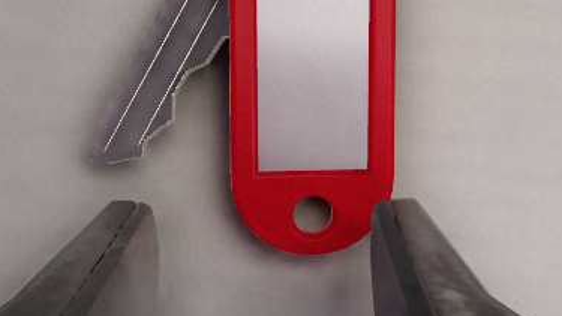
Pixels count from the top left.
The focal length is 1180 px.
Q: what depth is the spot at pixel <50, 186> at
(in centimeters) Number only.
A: 16
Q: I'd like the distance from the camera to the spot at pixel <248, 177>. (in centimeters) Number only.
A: 16
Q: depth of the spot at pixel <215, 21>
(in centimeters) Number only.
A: 16
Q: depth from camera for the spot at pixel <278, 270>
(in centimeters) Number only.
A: 16
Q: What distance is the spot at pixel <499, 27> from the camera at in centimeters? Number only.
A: 16
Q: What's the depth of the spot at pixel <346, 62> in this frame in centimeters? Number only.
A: 16
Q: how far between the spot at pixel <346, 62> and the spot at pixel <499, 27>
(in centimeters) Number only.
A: 2
